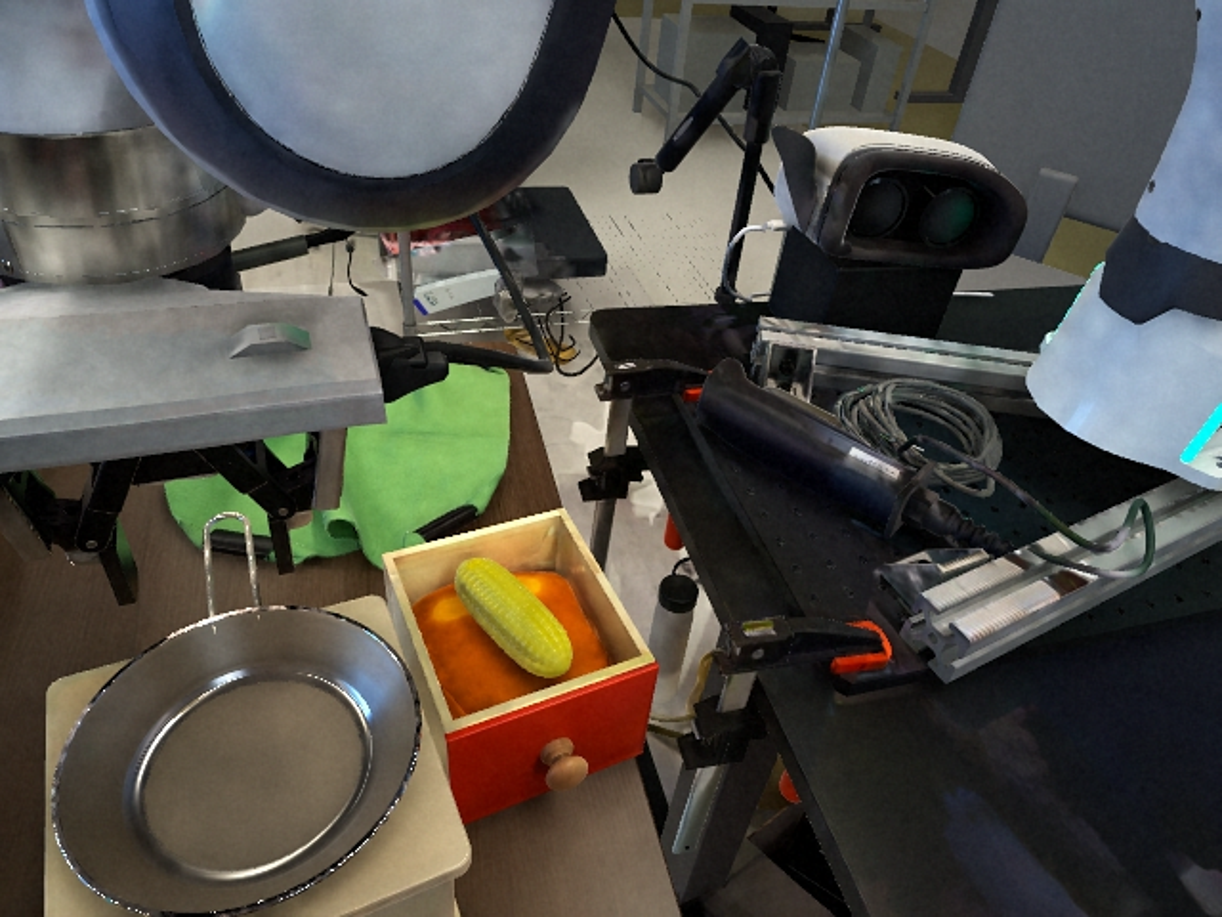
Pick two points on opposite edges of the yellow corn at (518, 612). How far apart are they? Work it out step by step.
Actual span: about 3.2 cm
Endpoints: (492, 638), (535, 596)
Span in pixels = sqrt((535 - 492)^2 + (638 - 596)^2) = 60 px
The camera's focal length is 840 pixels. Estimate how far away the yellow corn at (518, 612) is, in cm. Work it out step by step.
Distance from the camera = focal length * actual span / span in pixels = 840 * 3.2 / 60 = 44.8 cm
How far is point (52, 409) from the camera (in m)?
0.219
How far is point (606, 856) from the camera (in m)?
0.452
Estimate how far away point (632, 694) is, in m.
0.449
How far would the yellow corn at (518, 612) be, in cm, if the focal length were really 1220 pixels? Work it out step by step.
Distance from the camera = focal length * actual span / span in pixels = 1220 * 3.2 / 60 = 65.1 cm
